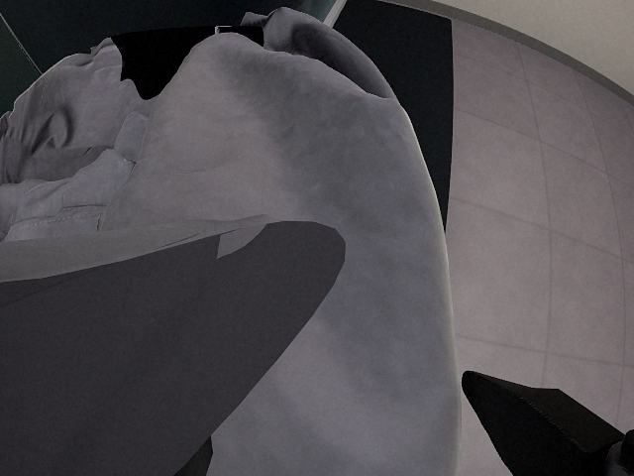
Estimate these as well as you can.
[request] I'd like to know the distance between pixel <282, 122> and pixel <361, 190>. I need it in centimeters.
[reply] roughly 5cm
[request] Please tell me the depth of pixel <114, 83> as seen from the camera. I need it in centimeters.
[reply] That's 17cm.
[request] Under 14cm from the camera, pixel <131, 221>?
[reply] Yep
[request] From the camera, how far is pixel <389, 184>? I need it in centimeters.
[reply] Approximately 10cm.
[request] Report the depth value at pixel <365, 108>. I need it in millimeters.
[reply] The camera is 112mm from pixel <365, 108>.
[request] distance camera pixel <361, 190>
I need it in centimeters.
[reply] 11cm, roughly.
